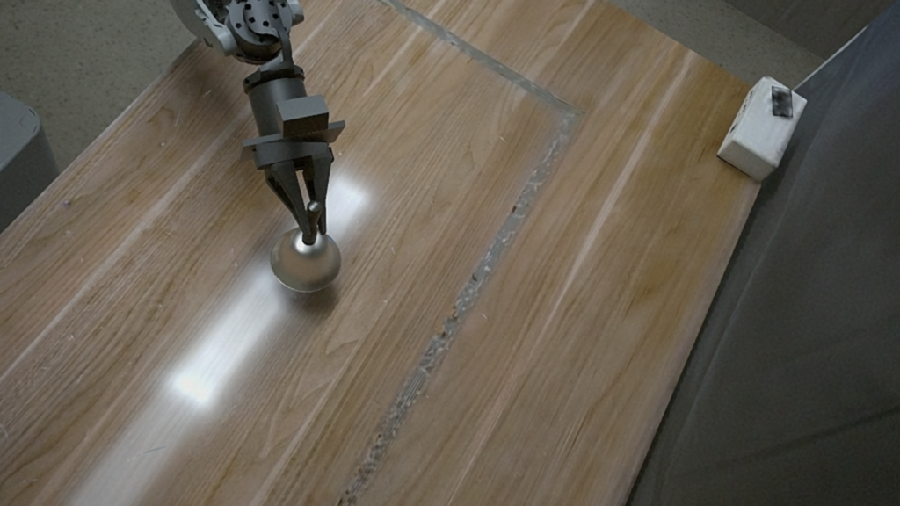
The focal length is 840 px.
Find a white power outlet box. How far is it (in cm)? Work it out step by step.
Location: (772, 134)
Opposite edges: (737, 115), (789, 141)
Apparent size = √((789 − 737)² + (141 − 115)²) = 58 px
Real size ≈ 8.1 cm
Depth = focal length × real size ÷ apparent size = 840 × 8.1 ÷ 58 = 117.3 cm
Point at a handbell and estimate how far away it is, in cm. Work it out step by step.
Location: (304, 263)
Opposite edges: (287, 231), (337, 274)
Apparent size = √((337 − 287)² + (274 − 231)²) = 66 px
Real size ≈ 7.4 cm
Depth = focal length × real size ÷ apparent size = 840 × 7.4 ÷ 66 = 94.2 cm
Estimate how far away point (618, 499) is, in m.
0.93
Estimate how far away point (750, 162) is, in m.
1.15
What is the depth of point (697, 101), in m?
1.21
